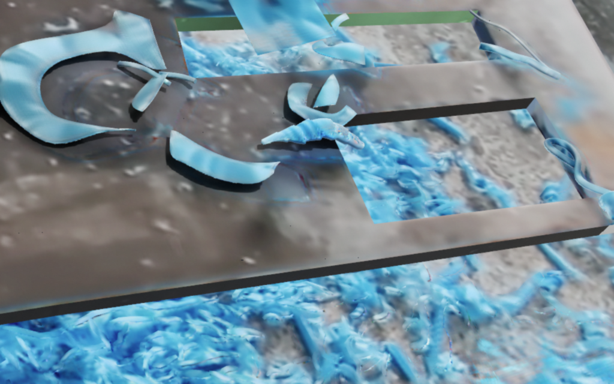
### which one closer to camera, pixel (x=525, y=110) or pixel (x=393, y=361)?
Pixel (x=393, y=361) is the nearer one.

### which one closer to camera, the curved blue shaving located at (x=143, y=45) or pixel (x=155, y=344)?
The curved blue shaving located at (x=143, y=45) is the nearer one.

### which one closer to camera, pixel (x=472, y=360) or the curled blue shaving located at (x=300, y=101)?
The curled blue shaving located at (x=300, y=101) is the nearer one.

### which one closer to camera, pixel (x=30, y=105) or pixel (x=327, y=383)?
Pixel (x=30, y=105) is the nearer one.

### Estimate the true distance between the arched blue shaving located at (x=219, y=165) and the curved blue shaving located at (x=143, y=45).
Close to 6.8 cm.

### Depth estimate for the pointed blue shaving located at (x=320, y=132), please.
The depth is 43.7 cm.

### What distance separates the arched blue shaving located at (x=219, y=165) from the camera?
41.6 cm from the camera.

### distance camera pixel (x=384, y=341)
Approximately 102.1 cm.

